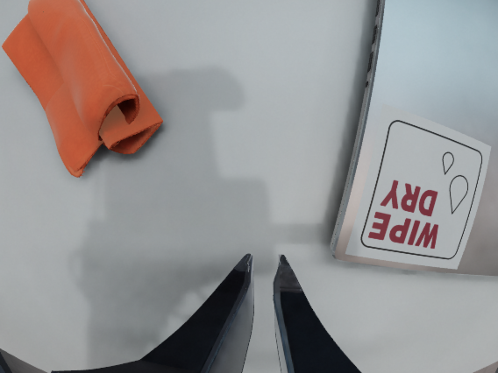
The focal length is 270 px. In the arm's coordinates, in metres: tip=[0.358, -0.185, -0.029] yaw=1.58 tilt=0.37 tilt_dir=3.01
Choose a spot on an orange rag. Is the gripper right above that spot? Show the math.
Orange rag: at (71, 72)
Spot straight below the gripper: (268, 223)
Offset right in the image: about -0.120 m
Offset up in the image: about 0.097 m
Image right, in the arm's axes = (cos(yaw), sin(yaw)) = (cos(1.58), sin(1.58)) = (-0.009, 1.000)
Image up, in the arm's axes = (-sin(yaw), cos(yaw)) = (-1.000, -0.009)
Move = offset right * image right + offset up * image up = -0.120 * (-0.009, 1.000) + 0.097 * (-1.000, -0.009) = (-0.096, -0.121) m
Target = tip + move = (0.358, -0.185) + (-0.096, -0.121) = (0.262, -0.306) m
Distance to move = sqrt((-0.096)^2 + (-0.121)^2) = 0.154 m
Lined up (within 0.02 m)? 0.154 >= 0.02, so no
